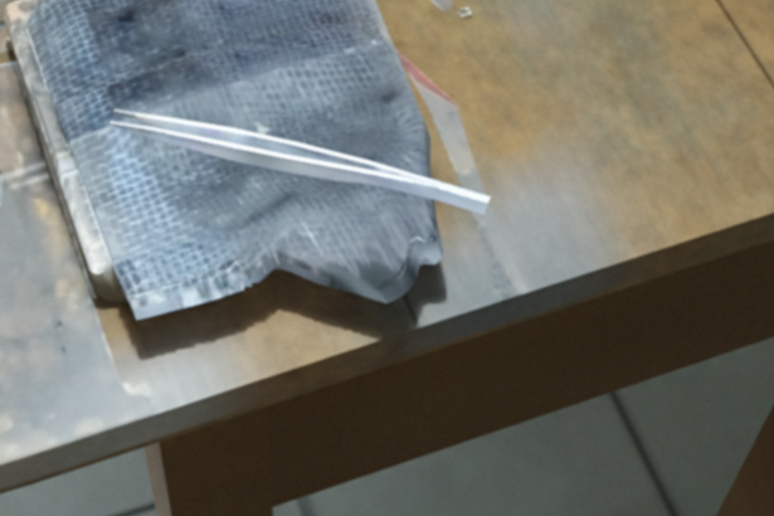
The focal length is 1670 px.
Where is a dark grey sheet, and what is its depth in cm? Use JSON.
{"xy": [251, 42], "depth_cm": 68.3}
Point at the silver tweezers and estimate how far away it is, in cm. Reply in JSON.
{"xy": [327, 169], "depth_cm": 64.3}
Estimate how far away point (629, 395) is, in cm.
158.9
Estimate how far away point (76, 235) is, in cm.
66.7
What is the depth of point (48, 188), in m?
0.698
